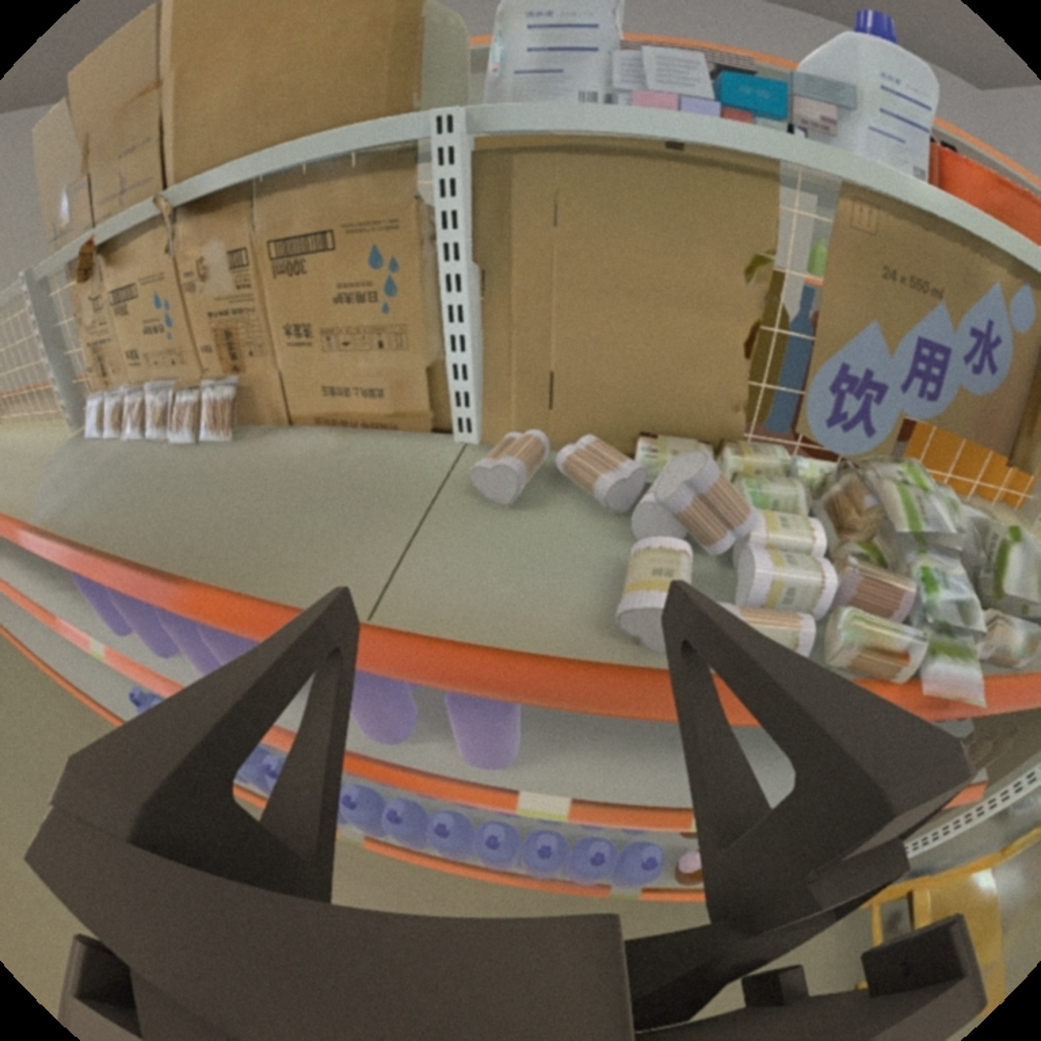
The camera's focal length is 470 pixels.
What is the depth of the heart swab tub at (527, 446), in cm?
49.0
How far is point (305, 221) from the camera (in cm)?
42.3
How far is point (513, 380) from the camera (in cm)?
49.3
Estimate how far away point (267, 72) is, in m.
0.299
